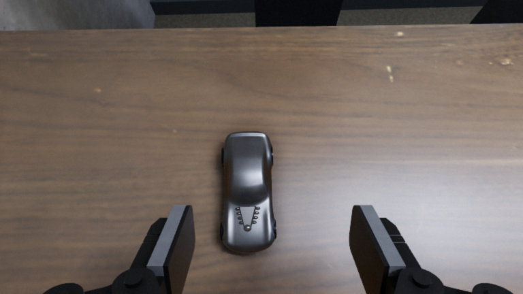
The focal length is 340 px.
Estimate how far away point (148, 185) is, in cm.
22.1
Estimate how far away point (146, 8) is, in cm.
124.6
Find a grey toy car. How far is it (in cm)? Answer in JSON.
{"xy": [248, 207], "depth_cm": 19.9}
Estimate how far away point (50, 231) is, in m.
0.21
